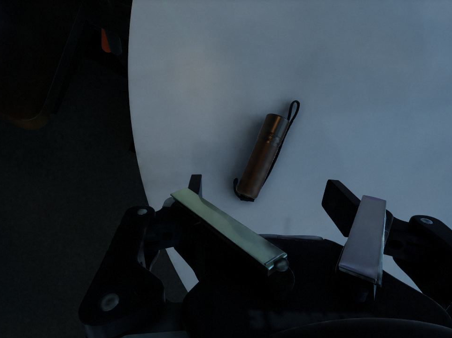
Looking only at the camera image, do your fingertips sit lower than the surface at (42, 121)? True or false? True
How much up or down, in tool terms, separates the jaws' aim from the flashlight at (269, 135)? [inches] Up: 0.6 inches
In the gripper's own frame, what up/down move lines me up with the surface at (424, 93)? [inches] Up: 2.0 inches
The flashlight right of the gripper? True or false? True
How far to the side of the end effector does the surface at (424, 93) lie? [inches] Right: 8.3 inches
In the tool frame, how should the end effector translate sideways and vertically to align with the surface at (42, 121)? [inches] Left: 9.0 inches, then up: 1.0 inches
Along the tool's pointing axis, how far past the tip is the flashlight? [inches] ~3.2 inches
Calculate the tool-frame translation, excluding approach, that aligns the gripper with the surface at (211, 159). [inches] Left: 1.7 inches, then down: 0.6 inches
